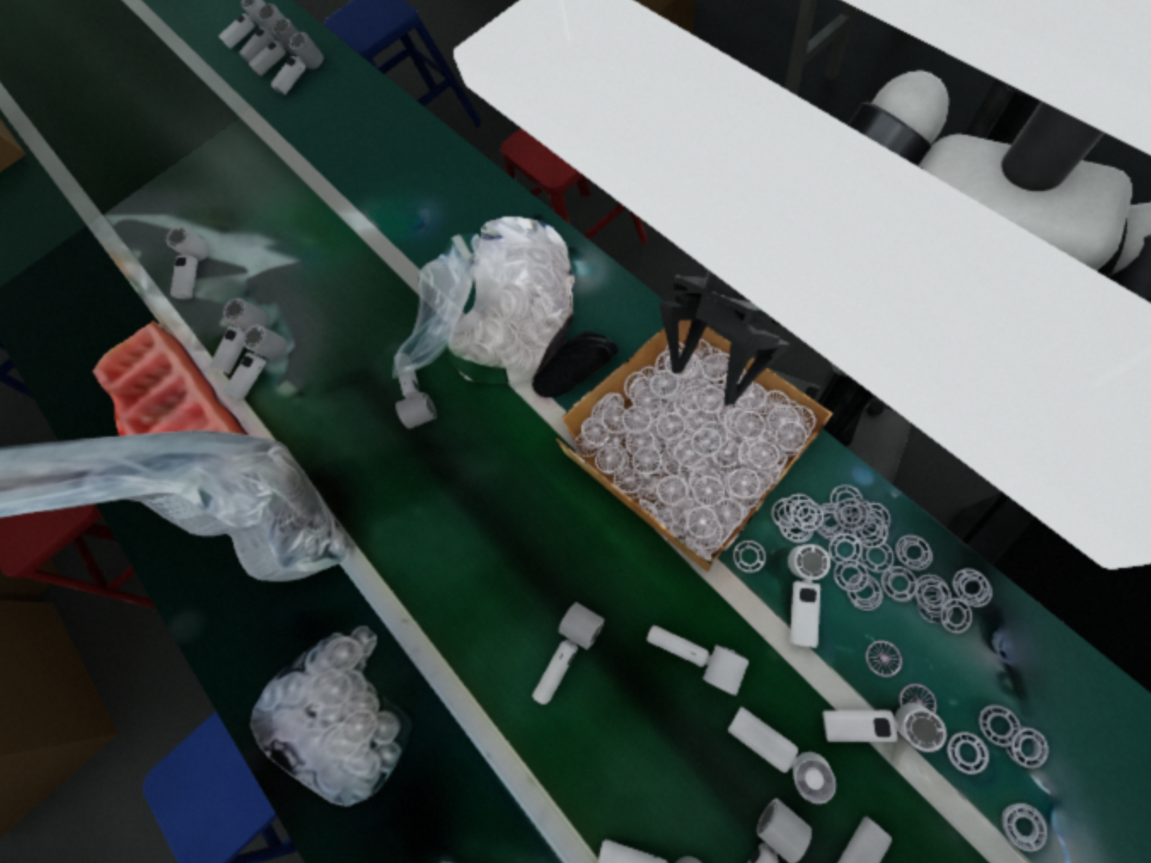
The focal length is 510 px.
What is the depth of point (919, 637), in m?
0.793
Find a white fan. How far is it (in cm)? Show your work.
Location: (809, 560)
Edges: (809, 544), (809, 645)
Apparent size = 645 − 544 = 101 px
Physical size ≈ 15.5 cm
Distance = focal length × physical size ÷ apparent size = 510 × 15.5 ÷ 101 = 78.3 cm
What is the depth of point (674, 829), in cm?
75.2
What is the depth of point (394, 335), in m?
1.068
